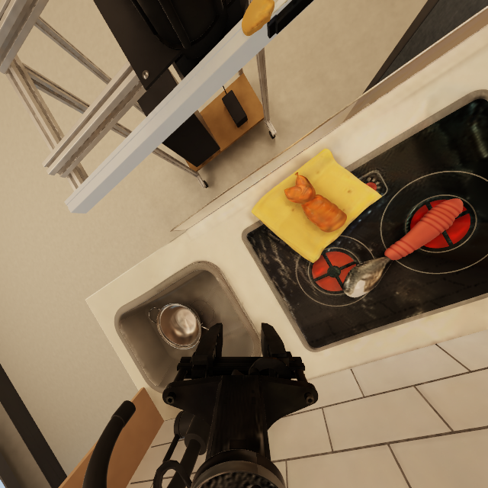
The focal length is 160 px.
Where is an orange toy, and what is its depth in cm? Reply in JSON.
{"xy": [316, 204], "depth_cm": 16.9}
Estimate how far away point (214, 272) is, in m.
0.227
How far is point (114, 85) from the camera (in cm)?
19.3
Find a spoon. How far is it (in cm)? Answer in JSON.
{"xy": [361, 285], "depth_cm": 18.1}
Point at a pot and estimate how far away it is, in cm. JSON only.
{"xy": [177, 329], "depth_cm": 33.7}
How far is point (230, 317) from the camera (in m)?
0.312
